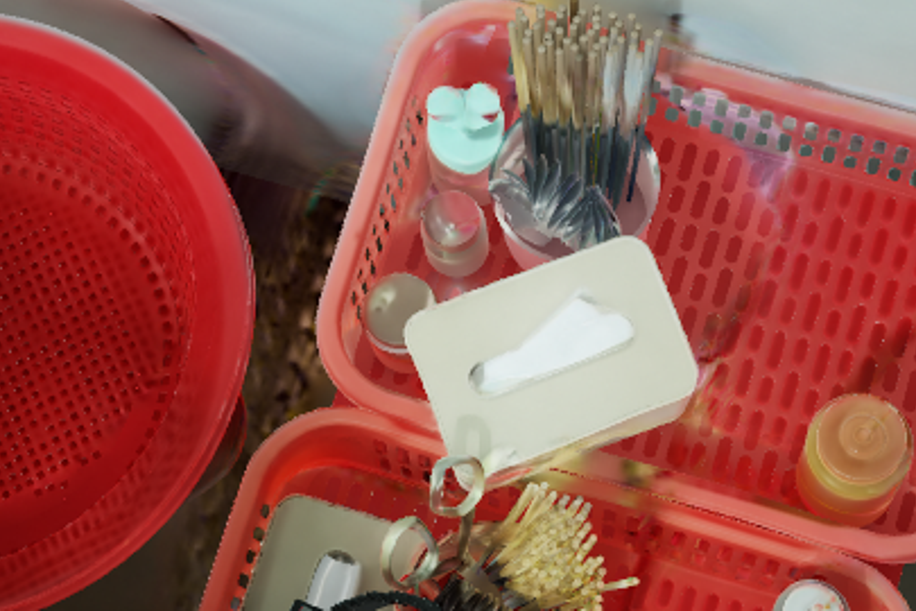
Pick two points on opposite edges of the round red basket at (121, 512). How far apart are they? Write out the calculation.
Physical size ≈ 39.9 cm
Edge pixels: (94, 45), (94, 569)
Apparent size = 569 - 45 = 524 px
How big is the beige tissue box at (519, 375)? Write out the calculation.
Physical size ≈ 17.1 cm
Edge pixels: (432, 409), (678, 314)
Apparent size = √((678 - 432)² + (409 - 314)²) = 264 px
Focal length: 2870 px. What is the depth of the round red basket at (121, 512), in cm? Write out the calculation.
Depth = focal length · physical size / apparent size = 2870 · 39.9 / 524 = 218.5 cm
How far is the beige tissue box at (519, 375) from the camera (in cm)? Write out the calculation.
Depth = focal length · physical size / apparent size = 2870 · 17.1 / 264 = 185.9 cm
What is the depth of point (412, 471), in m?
1.994
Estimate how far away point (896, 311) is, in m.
2.049
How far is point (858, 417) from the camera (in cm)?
185.7
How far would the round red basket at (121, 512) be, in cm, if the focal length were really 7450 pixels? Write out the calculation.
Depth = focal length · physical size / apparent size = 7450 · 39.9 / 524 = 567.3 cm
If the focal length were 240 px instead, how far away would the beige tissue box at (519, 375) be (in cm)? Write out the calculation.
Depth = focal length · physical size / apparent size = 240 · 17.1 / 264 = 15.5 cm
